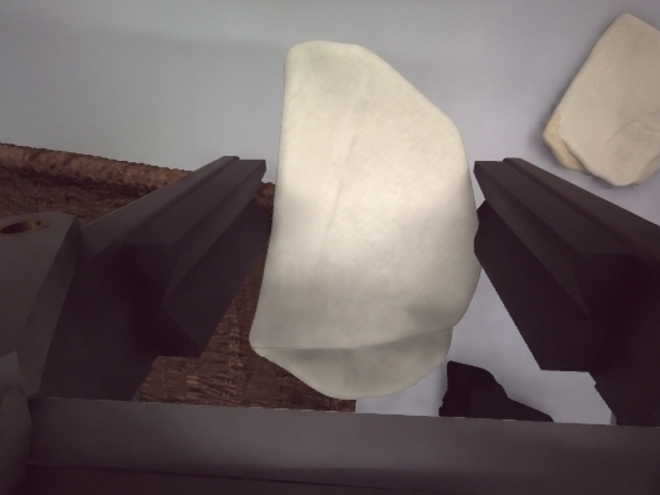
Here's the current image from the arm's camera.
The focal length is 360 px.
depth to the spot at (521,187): 2.9 in.
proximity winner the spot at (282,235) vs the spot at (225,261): The spot at (225,261).
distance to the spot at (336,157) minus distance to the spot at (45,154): -2.3 in.
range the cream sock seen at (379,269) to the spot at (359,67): 2.1 in.
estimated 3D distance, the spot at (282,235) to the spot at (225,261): 1.0 in.
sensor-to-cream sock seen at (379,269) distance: 3.8 in.
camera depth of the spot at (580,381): 10.2 in.
